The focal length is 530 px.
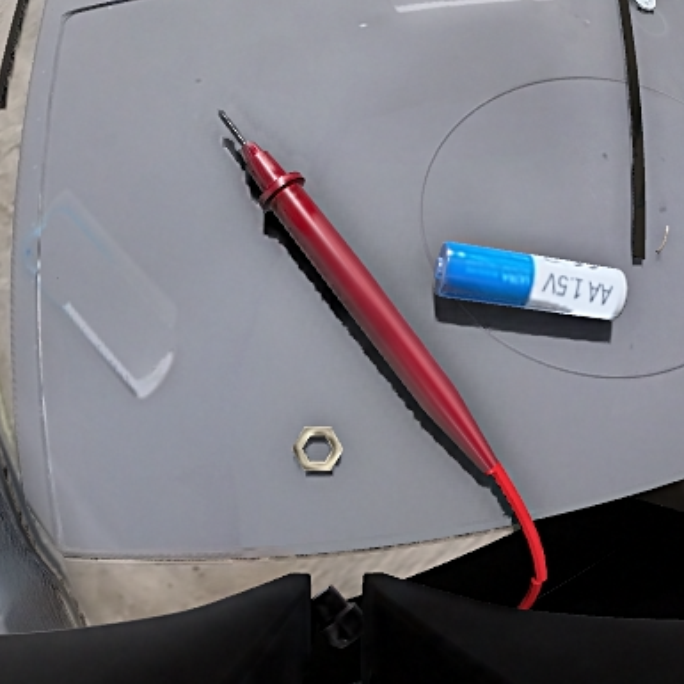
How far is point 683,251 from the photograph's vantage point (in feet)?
0.46

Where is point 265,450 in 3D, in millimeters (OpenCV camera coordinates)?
(-19, 27, 131)

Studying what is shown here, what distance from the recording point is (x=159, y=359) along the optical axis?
132 mm

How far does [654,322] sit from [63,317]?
0.17m

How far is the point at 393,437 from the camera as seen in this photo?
0.13m

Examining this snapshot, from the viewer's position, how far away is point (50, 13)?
5.50 inches

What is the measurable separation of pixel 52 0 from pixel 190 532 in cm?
18.0

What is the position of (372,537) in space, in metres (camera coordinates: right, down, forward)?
(0.008, 0.050, 0.130)

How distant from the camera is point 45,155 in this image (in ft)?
0.45

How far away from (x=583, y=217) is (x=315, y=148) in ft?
0.26

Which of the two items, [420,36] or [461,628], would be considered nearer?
[461,628]

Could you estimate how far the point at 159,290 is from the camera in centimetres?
13.4

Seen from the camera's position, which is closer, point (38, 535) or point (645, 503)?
point (38, 535)

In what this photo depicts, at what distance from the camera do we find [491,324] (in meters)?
0.14

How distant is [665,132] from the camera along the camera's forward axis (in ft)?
0.47

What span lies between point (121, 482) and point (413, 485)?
0.247ft
